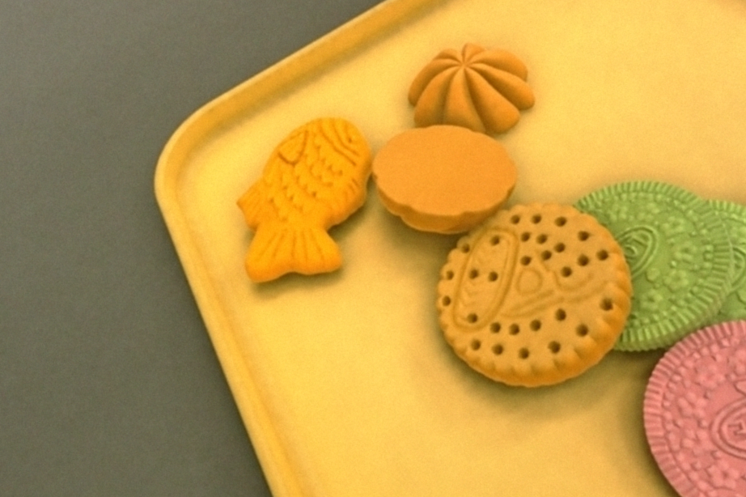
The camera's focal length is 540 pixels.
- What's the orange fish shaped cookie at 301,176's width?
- 0.043 m
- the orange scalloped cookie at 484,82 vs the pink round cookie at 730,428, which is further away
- The orange scalloped cookie
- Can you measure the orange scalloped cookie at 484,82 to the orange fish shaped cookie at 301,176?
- 0.069 m
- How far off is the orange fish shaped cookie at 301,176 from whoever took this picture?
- 0.174 m
